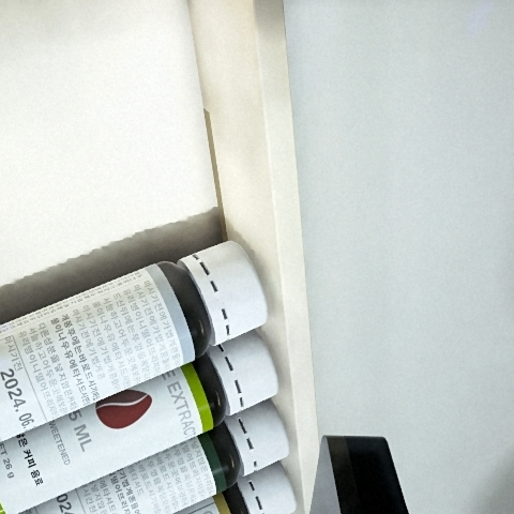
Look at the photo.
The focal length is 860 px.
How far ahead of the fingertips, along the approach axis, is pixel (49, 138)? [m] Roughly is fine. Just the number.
0.09
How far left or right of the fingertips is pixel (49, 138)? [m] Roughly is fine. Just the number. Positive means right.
-0.02
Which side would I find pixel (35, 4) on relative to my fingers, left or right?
left
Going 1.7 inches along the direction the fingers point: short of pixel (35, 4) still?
Yep.
